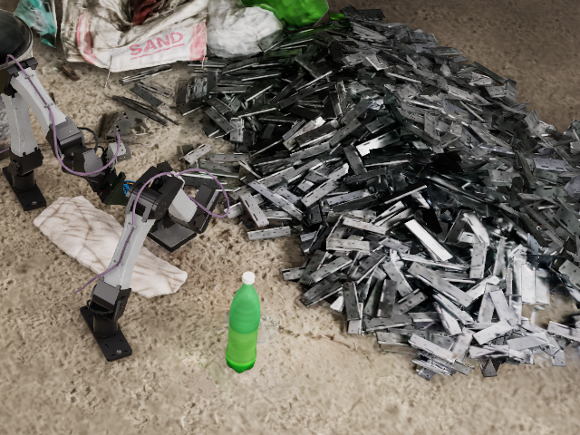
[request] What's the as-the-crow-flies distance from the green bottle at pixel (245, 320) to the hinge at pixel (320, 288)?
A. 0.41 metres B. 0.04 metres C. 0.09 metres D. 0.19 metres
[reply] A
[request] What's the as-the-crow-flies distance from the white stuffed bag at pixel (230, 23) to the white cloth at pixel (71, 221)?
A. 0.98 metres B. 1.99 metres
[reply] A
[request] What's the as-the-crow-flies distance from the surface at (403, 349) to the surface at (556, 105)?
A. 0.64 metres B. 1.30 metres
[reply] B
